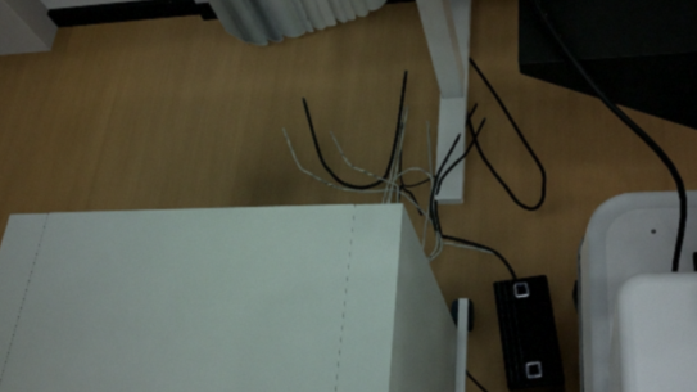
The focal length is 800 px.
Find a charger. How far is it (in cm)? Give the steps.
Position in the image: (533, 319)
Endpoints: (500, 341), (556, 333)
Span in the image = √((556 - 500)² + (341 - 333)²) = 57 px
Real span ≈ 10.3 cm
Depth = focal length · real span / span in the image = 800 · 10.3 / 57 = 144.6 cm
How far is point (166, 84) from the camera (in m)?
2.073
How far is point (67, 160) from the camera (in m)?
2.037
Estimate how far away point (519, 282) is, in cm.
153.8
